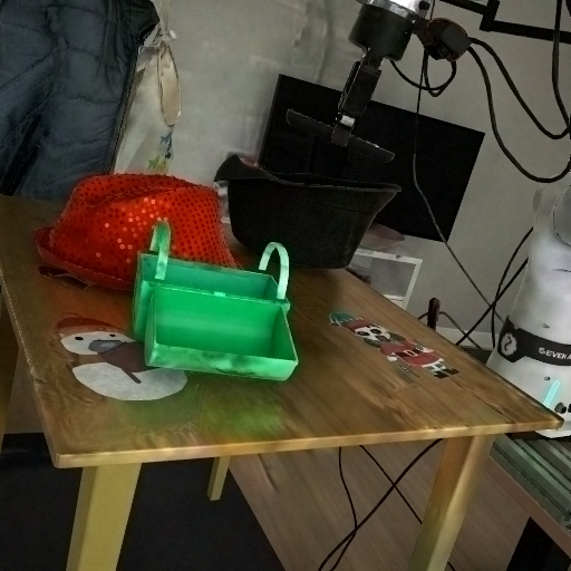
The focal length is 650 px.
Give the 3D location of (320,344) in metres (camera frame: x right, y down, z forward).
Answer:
(0.037, 0.062, 0.683)

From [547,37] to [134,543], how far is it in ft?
4.67

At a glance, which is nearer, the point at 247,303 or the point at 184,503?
the point at 247,303

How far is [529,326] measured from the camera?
997 millimetres

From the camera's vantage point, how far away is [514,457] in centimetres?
95.8

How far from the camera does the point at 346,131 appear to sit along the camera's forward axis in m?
0.85

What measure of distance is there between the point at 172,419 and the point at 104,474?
0.06 m

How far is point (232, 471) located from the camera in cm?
206.6

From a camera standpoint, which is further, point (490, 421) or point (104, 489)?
point (490, 421)

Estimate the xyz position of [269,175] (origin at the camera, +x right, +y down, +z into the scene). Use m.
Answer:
(-0.022, -0.146, 0.867)

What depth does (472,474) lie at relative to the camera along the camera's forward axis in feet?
2.26

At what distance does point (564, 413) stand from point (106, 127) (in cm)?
86.4

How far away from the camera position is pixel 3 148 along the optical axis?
1.00m

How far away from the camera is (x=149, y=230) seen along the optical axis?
0.69m

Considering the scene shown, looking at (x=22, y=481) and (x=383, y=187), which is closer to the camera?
(x=383, y=187)

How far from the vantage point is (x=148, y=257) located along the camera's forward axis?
62.8 centimetres

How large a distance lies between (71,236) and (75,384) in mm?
242
